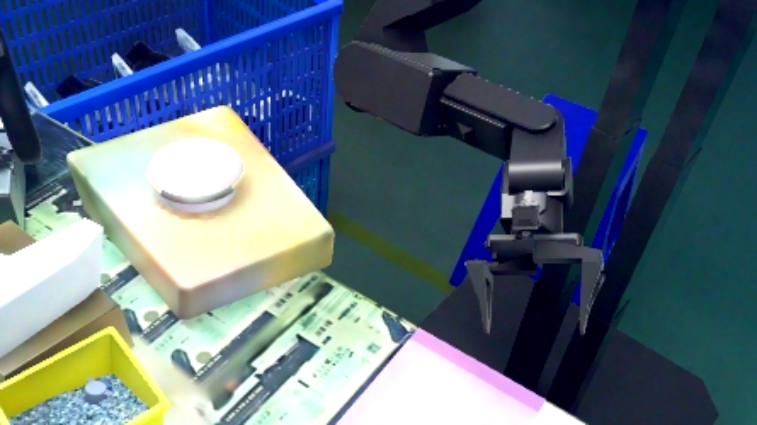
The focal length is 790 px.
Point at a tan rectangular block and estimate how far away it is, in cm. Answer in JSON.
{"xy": [182, 269], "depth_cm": 92.7}
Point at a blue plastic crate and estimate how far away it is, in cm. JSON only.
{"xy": [261, 29], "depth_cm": 152.3}
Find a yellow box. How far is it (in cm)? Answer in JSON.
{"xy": [97, 347], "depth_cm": 85.2}
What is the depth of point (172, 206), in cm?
98.6
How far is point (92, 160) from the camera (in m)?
1.04
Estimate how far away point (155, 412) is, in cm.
79.2
